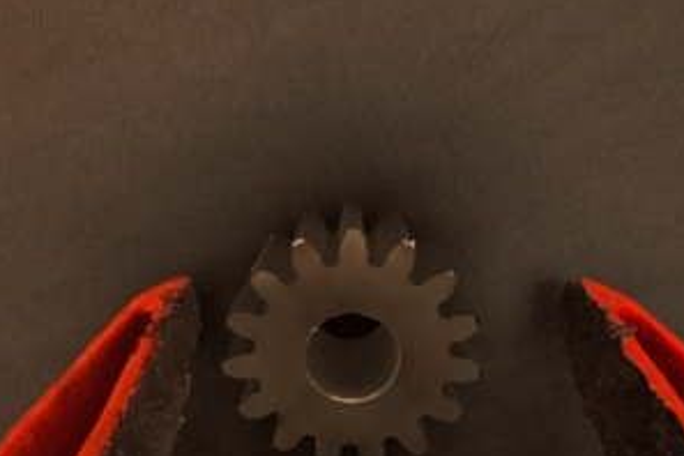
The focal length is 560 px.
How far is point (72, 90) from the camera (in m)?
0.11
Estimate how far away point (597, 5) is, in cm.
10.0
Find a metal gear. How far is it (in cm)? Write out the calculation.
Position in the image: (424, 367)
Edge pixels: (244, 281), (458, 397)
Size in the image = √((458 - 244)² + (397 - 281)²) = 243 px
Physical size ≈ 4.1 cm
Distance from the camera = focal length · physical size / size in the image = 560 · 4.1 / 243 = 9.4 cm
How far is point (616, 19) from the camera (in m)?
0.10
